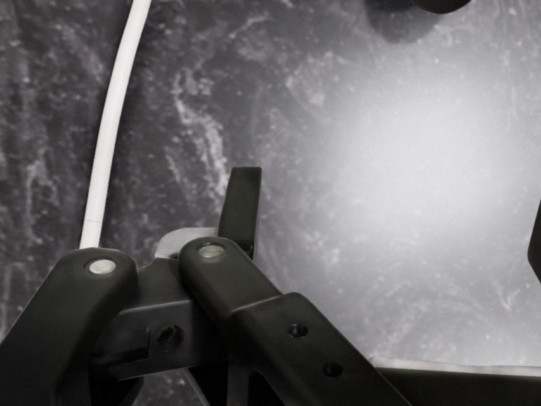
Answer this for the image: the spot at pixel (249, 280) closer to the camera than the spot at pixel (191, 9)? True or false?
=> True
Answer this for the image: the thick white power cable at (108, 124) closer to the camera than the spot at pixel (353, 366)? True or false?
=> False
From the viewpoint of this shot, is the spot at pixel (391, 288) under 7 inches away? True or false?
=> False
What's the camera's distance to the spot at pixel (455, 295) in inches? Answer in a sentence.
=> Looking through the camera, the spot at pixel (455, 295) is about 13.4 inches away.
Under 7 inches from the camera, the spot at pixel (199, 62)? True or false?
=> False
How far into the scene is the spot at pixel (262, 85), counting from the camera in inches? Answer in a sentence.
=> Along the camera's viewing axis, the spot at pixel (262, 85) is 13.5 inches out.
